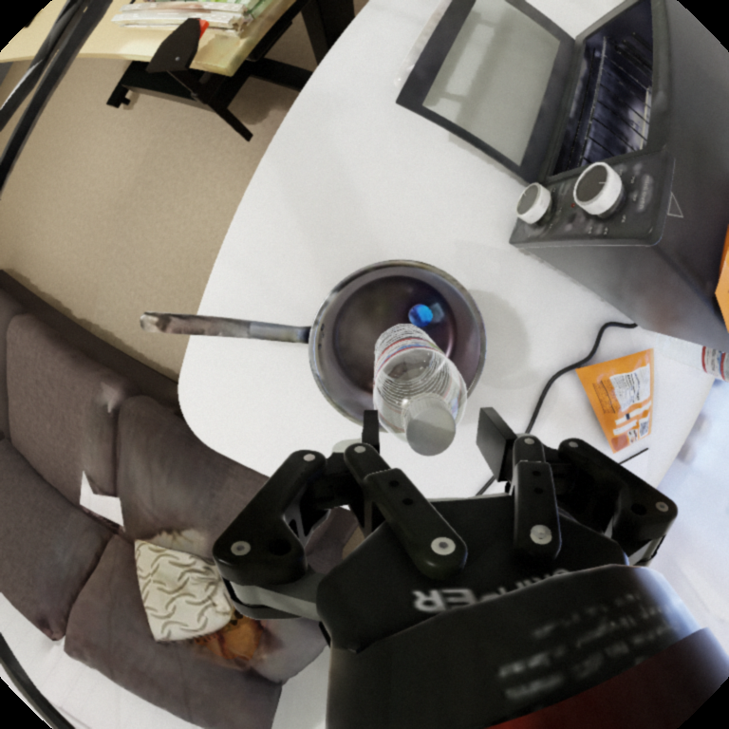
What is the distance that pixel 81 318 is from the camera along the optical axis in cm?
110.9

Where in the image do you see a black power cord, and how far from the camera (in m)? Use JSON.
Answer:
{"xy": [608, 325], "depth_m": 0.340}

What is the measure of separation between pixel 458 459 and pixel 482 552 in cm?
34.6

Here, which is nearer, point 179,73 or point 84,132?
point 179,73

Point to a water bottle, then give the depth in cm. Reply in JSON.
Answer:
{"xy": [402, 369], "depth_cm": 19.5}

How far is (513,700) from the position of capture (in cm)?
2.0

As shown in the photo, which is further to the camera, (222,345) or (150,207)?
(150,207)

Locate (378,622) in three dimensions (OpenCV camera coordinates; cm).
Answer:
(0.3, 5.2, 5.3)

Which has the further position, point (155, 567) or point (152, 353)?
point (152, 353)

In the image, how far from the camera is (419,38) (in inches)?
9.27

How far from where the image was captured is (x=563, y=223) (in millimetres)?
226

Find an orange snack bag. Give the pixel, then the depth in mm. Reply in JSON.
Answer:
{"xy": [608, 385], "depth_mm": 347}

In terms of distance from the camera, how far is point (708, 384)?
363 millimetres

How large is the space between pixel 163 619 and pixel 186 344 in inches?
38.81

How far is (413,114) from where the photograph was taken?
294 mm

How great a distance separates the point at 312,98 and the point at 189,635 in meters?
1.308

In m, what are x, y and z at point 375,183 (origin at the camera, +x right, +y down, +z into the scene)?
(0.012, -0.193, 0.317)

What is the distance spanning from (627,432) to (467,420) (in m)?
0.261

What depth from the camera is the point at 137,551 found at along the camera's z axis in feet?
2.710

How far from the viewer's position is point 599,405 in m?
0.358
